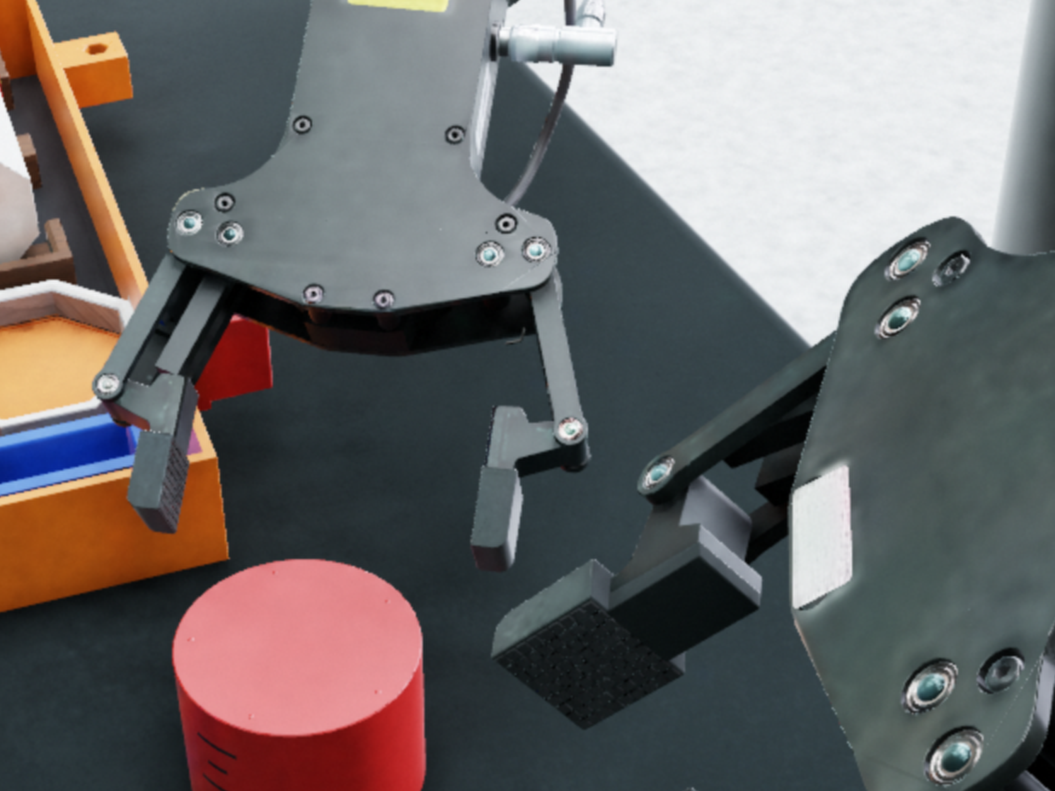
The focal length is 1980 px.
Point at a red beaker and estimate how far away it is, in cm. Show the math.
Pixel: (288, 643)
Edges: (180, 712), (424, 705)
Size in the image = √((424 - 180)² + (712 - 705)²) = 244 px
Real size ≈ 5.4 cm
Depth = focal length × real size / size in the image = 1980 × 5.4 / 244 = 43.8 cm
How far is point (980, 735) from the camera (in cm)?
18.1
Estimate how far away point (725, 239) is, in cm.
191.7
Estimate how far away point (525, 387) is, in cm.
57.4
